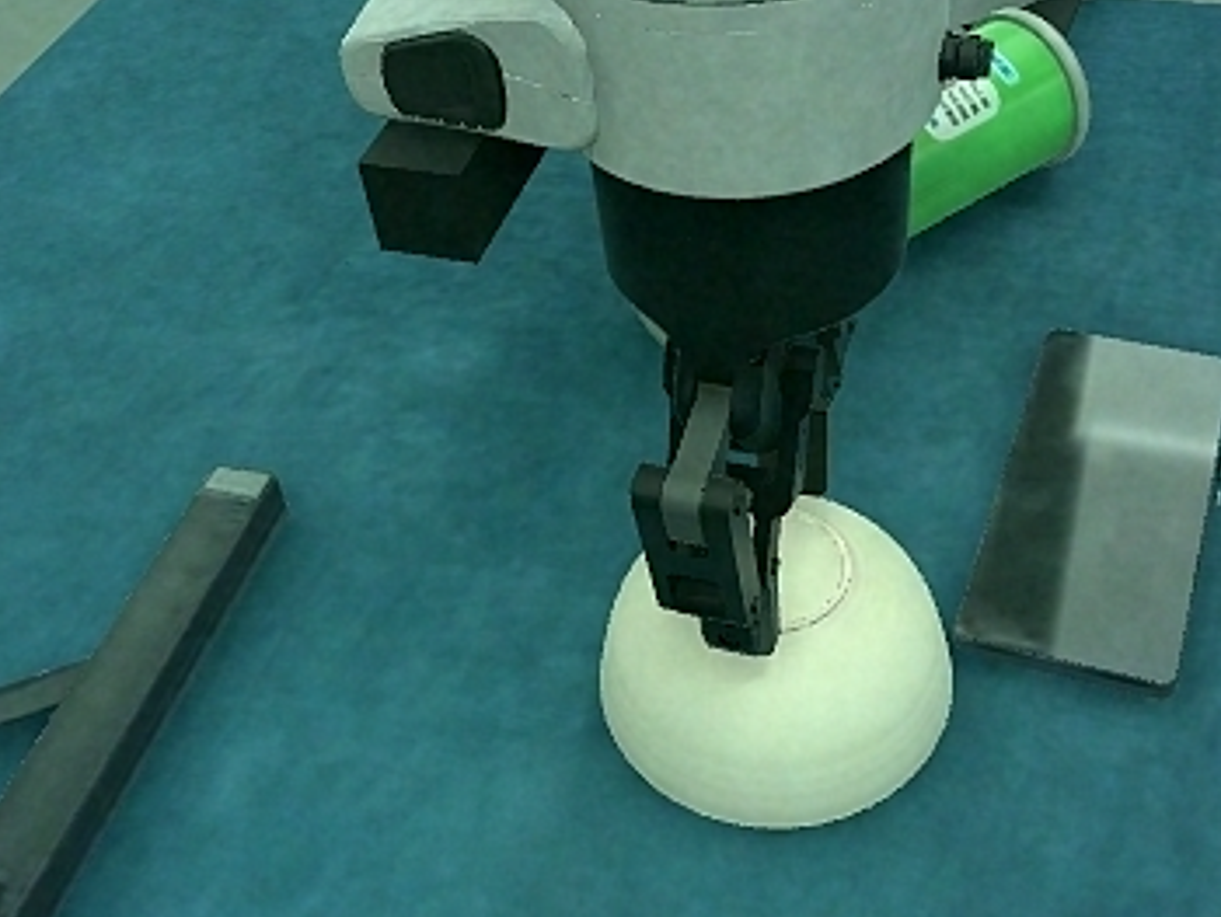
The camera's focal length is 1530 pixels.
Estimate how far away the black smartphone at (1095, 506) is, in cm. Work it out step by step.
Actual span ≈ 7.1 cm
Edge pixels: (998, 484), (1206, 532)
Span in the image = √((1206 − 998)² + (532 − 484)²) = 213 px
Distance from the camera = focal length × actual span / span in the image = 1530 × 7.1 / 213 = 51.0 cm
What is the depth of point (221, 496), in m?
0.559
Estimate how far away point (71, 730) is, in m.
0.493
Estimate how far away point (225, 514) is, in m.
0.553
